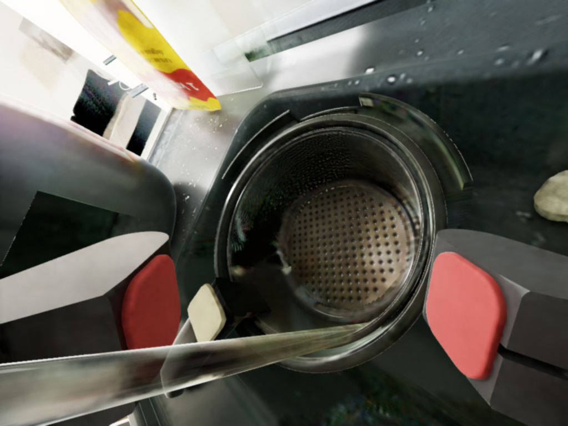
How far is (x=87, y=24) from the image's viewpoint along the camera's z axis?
29.8 centimetres

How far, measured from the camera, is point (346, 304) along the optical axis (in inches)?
9.78

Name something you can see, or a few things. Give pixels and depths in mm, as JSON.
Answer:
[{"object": "black fryer basket", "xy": [314, 214], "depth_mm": 310}, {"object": "yellow red packet", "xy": [182, 93], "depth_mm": 350}, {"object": "long thin spout", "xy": [143, 374], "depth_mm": 45}]

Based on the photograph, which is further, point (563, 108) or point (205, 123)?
point (205, 123)

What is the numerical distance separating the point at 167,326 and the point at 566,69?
0.249 meters

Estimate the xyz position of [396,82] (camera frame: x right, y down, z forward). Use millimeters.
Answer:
(97, -112, 190)

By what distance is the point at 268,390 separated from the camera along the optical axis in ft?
0.616

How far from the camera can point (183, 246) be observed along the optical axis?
30.8 centimetres

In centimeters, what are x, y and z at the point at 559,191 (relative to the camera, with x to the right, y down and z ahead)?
(20.6, -1.6, 16.4)

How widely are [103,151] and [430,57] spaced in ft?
1.149

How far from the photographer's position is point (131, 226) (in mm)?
386

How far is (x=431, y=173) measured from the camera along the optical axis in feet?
0.483

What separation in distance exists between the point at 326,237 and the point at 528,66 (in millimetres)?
218

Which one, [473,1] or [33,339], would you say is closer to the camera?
[33,339]

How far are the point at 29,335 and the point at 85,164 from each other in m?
0.261

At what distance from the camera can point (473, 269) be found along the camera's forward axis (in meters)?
0.066

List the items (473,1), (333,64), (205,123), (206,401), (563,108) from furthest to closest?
(205,123), (333,64), (206,401), (473,1), (563,108)

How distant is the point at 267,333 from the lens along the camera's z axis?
19.4 centimetres
